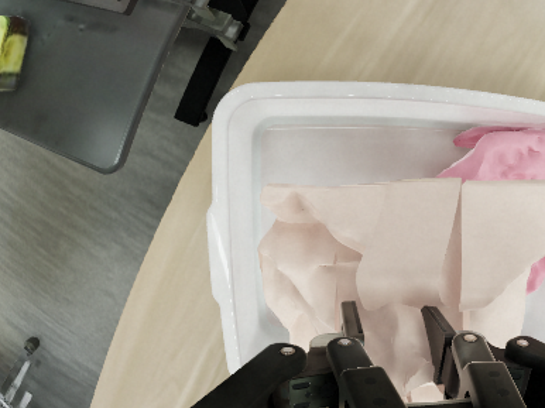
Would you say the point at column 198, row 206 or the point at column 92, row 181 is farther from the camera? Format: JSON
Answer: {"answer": "point at column 92, row 181"}
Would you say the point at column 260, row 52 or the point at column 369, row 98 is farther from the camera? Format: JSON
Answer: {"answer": "point at column 260, row 52"}
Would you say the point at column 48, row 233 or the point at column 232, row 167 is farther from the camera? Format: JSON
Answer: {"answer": "point at column 48, row 233"}
